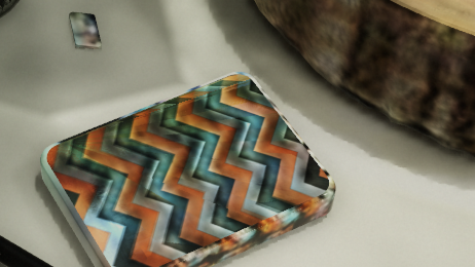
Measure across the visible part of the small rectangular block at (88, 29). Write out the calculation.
Physical size ≈ 1.2 cm
Opposite edges: (73, 33), (97, 27)
Apparent size = √((97 - 73)² + (33 - 27)²) = 25 px
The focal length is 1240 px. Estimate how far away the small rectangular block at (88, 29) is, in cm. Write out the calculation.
Distance = focal length × physical size / apparent size = 1240 × 1.2 / 25 = 59.5 cm
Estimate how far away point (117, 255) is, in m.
0.50
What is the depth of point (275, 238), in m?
0.52
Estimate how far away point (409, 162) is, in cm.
54.8
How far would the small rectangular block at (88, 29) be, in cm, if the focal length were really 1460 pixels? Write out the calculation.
Distance = focal length × physical size / apparent size = 1460 × 1.2 / 25 = 70.1 cm
